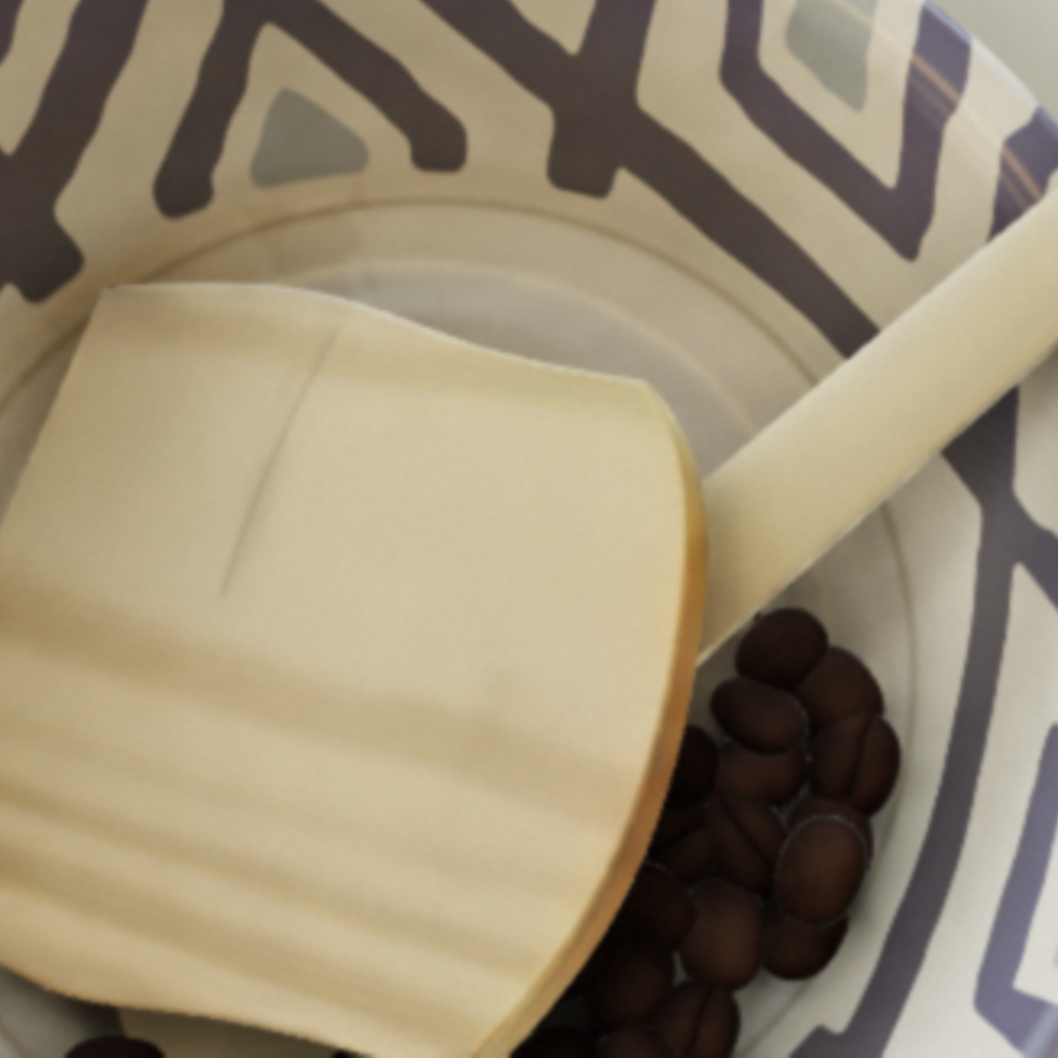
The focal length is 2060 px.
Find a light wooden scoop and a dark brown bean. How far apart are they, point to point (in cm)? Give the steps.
Light wooden scoop: at (292, 787), depth ~ 17.6 cm
Dark brown bean: at (774, 642), depth ~ 20.3 cm
Offset across the image ~ 4.2 cm
Depth offset = 20.3 - 17.6 = 2.7 cm
Distance = sqrt(offset across the image**2 + depth offset**2) = sqrt(4.2**2 + 2.7**2) = 5.0 cm
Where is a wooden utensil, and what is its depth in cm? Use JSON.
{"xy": [833, 431], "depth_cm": 18.2}
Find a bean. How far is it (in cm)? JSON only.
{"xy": [645, 975], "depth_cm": 19.1}
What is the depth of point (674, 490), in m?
0.177
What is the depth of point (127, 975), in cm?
17.4
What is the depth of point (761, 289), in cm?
21.5
